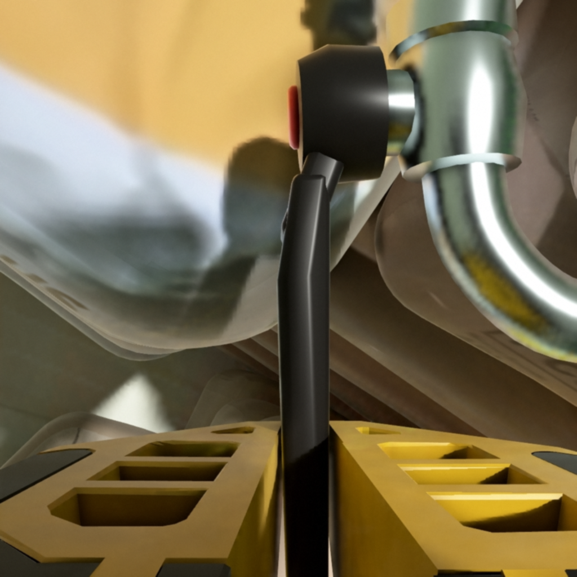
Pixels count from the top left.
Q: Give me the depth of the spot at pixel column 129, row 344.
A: 27.7 centimetres
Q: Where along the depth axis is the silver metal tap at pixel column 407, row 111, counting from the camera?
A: 8.4 centimetres
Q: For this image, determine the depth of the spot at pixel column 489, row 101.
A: 8.1 centimetres
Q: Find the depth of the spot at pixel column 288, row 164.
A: 11.7 centimetres
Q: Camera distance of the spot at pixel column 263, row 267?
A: 12.3 centimetres
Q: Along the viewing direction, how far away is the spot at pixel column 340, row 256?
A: 14.4 centimetres
